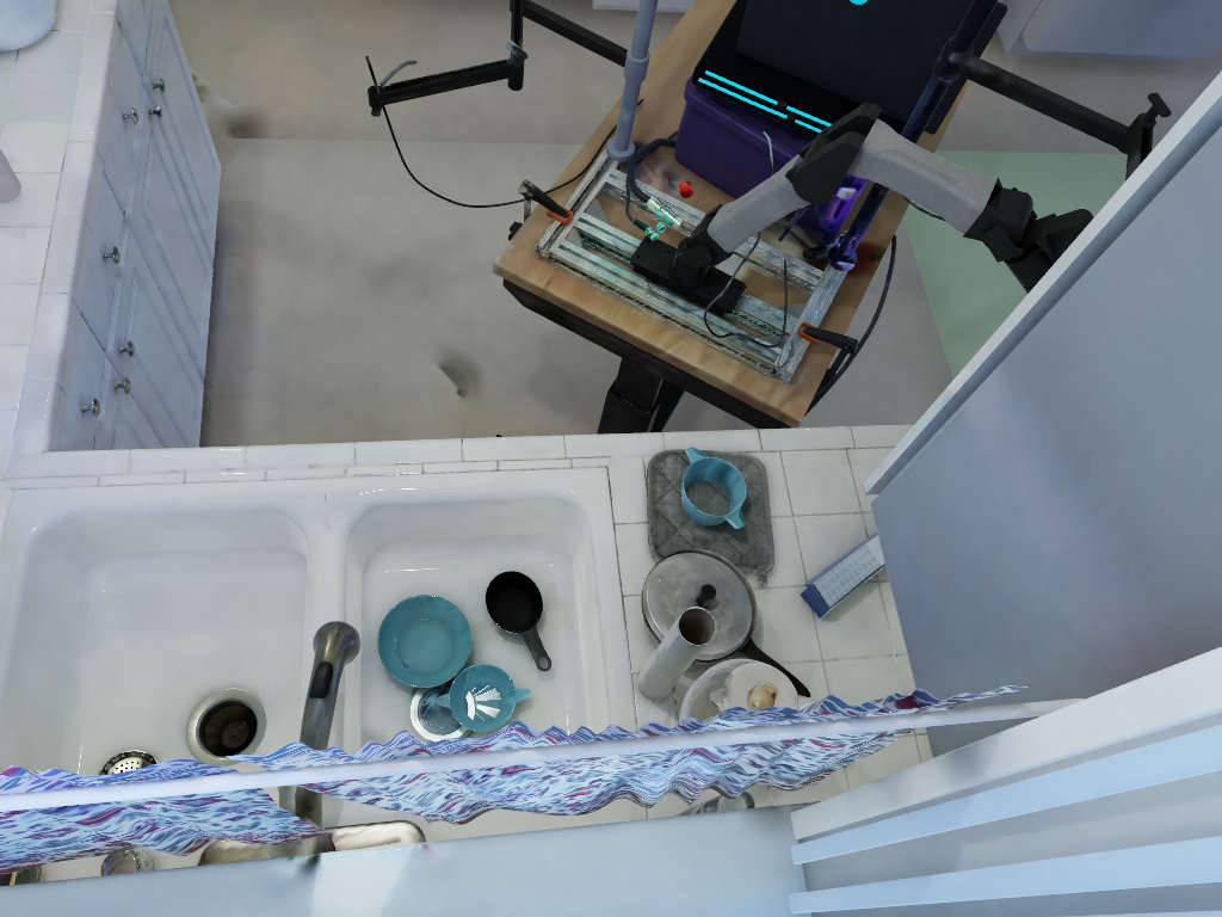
Out of the teal dish seen at (414,639) and the tall gray tube seen at (684,650), the one further from the camera is the teal dish.
